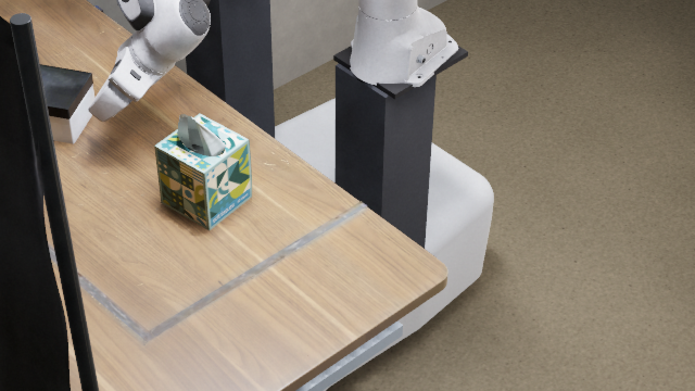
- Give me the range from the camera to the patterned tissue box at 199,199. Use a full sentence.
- Measured from the camera, the patterned tissue box at 199,199 is 2.20 m away.
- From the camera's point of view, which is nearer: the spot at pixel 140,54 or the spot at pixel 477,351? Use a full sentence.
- For the spot at pixel 140,54 versus the spot at pixel 477,351, closer to the camera is the spot at pixel 140,54.
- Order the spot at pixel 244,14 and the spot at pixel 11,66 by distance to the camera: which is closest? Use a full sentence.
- Between the spot at pixel 11,66 and the spot at pixel 244,14, the nearer to the camera turns out to be the spot at pixel 11,66.
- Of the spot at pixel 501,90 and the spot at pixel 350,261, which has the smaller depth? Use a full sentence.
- Between the spot at pixel 501,90 and the spot at pixel 350,261, the one closer to the camera is the spot at pixel 350,261.
